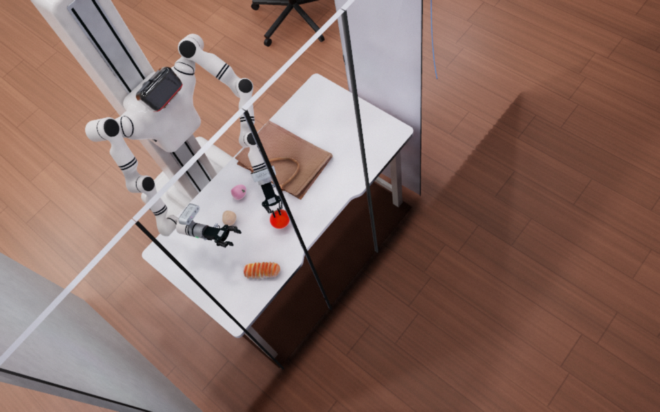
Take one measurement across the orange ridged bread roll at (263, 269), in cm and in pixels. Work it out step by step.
Actual size: about 15.2 cm
Opposite edges: (243, 271), (280, 269)
Size in pixels = sqrt((280 - 243)^2 + (271 - 269)^2) = 37 px
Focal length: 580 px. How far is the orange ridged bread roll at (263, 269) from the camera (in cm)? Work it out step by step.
Distance = focal length * actual size / size in pixels = 580 * 15.2 / 37 = 238.3 cm
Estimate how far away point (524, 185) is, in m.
3.23
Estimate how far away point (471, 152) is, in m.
3.37
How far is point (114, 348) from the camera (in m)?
2.60
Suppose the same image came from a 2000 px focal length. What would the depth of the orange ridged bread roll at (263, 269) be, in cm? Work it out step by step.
Distance = focal length * actual size / size in pixels = 2000 * 15.2 / 37 = 821.6 cm
